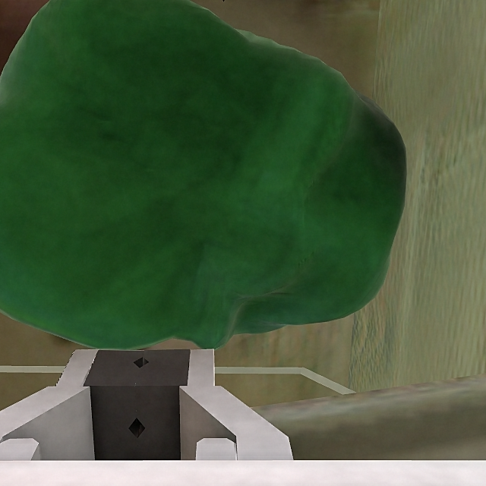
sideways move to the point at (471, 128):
right: 0.18m
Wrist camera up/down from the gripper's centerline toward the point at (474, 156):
up
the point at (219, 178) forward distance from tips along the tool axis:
0.14m
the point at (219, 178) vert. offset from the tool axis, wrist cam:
up: 0.02m
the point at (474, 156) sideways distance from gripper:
right: 0.18m
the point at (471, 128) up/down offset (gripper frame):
up: 0.04m
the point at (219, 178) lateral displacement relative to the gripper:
right: 0.02m
